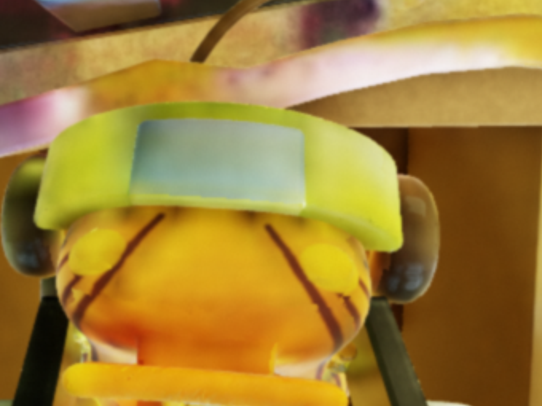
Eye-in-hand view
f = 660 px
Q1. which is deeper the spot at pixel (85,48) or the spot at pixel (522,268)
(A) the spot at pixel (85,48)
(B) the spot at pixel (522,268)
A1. (A)

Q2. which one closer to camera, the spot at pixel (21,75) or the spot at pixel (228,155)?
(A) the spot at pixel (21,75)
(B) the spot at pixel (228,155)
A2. (B)

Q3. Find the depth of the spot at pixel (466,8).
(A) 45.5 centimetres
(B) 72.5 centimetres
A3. (B)

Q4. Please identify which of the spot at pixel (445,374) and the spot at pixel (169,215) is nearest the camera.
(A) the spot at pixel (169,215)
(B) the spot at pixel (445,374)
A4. (A)

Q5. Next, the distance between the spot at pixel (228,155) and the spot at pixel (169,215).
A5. 1.5 centimetres

